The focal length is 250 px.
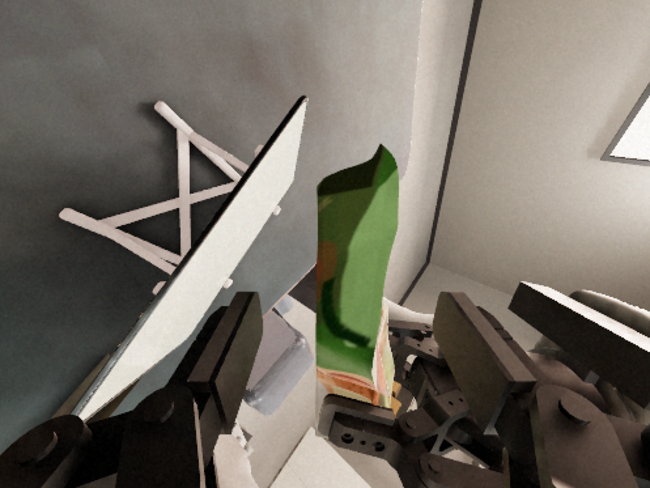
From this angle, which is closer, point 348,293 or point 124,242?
point 348,293

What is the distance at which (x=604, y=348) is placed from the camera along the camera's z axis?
0.133 metres

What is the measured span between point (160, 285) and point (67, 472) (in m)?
0.171

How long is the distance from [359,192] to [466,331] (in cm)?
6.3

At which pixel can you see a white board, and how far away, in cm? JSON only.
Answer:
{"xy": [117, 372], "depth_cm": 17.7}

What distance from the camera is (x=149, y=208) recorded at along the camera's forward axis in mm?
294

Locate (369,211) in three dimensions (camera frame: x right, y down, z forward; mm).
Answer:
(18, -14, 100)

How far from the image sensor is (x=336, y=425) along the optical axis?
0.125 m

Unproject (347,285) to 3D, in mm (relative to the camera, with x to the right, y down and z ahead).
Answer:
(8, 15, 88)

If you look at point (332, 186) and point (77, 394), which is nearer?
point (332, 186)

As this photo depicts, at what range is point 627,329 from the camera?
0.141 m

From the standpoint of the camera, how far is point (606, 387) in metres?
0.148

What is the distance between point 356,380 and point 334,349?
0.094 ft

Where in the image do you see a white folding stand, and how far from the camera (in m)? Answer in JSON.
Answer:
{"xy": [85, 223], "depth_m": 0.250}

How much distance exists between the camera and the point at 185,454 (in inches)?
1.75

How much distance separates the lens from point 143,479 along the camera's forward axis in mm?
41

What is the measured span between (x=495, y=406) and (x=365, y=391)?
0.078 metres

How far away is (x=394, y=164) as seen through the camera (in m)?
0.105

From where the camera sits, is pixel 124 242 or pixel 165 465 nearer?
pixel 165 465
